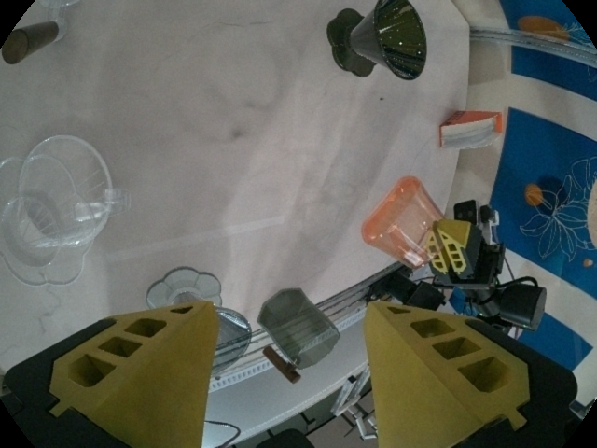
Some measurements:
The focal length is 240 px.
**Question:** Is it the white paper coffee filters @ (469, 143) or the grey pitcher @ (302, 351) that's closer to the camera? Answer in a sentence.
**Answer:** Pretty sure it's the grey pitcher.

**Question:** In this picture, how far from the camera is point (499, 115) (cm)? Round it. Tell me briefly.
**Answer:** About 39 centimetres from the camera.

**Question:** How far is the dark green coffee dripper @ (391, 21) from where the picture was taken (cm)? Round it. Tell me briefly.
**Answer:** Somewhere near 20 centimetres.

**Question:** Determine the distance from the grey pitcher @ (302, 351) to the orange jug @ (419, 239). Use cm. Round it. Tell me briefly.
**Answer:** Close to 25 centimetres.

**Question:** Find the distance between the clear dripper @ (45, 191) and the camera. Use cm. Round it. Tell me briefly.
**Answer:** Approximately 9 centimetres.

